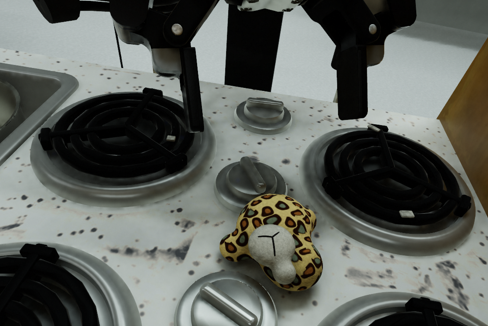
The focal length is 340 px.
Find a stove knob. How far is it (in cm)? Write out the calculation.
Location: (224, 319)
Endpoints: (173, 322), (277, 322)
Size in pixels = 277 - 173 = 104 px
True size: about 5.2 cm
Distance from the camera = focal length * true size / size in pixels = 340 * 5.2 / 104 = 17.0 cm
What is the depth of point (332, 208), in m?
0.226
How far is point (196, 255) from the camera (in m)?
0.198
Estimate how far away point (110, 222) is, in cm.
20.7
